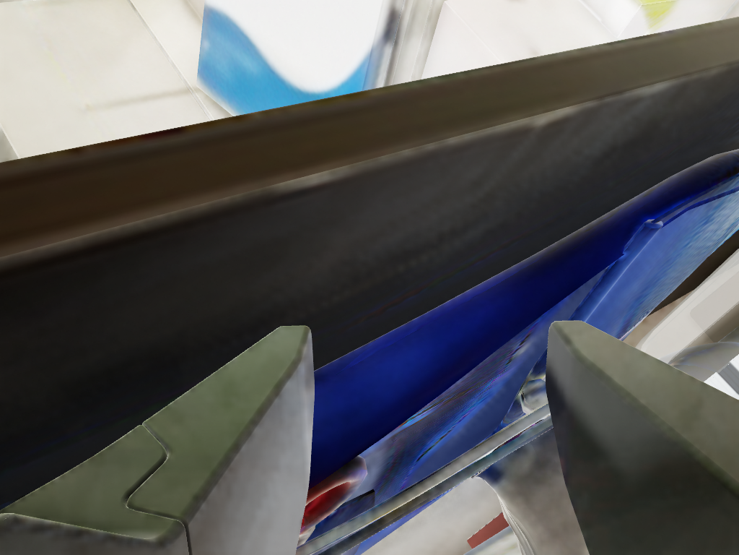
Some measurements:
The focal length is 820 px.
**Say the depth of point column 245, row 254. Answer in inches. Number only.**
5.7

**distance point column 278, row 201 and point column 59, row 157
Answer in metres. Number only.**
0.034

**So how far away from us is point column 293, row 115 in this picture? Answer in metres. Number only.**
0.140

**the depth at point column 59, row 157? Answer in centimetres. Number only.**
11.7

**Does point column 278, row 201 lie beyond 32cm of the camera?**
Nope.

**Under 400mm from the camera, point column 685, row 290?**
Nope.

